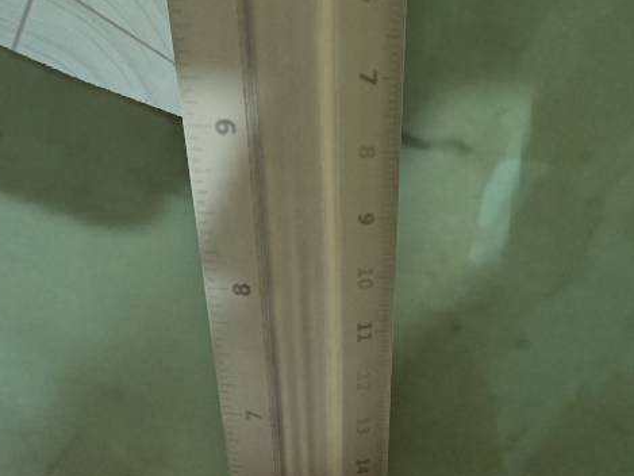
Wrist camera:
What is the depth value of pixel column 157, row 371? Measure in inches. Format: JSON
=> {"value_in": 4.7}
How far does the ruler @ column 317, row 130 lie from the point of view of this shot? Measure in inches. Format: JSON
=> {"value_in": 2.4}
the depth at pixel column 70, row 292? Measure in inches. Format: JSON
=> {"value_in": 4.6}
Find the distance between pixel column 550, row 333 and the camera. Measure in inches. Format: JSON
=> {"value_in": 4.4}
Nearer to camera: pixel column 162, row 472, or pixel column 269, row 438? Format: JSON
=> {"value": "pixel column 269, row 438"}
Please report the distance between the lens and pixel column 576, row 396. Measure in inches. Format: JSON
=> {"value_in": 4.5}
